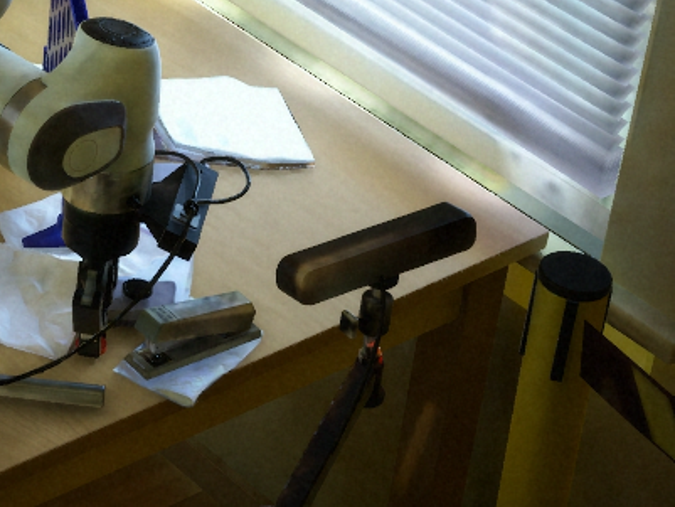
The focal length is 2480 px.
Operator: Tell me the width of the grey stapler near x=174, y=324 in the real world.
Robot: 0.06 m.
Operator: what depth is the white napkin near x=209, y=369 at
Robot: 2.45 m.
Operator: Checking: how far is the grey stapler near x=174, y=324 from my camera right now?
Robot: 2.42 m.
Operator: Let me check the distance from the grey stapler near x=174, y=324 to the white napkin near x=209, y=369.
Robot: 0.06 m.
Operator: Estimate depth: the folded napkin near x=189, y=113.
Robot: 2.84 m.
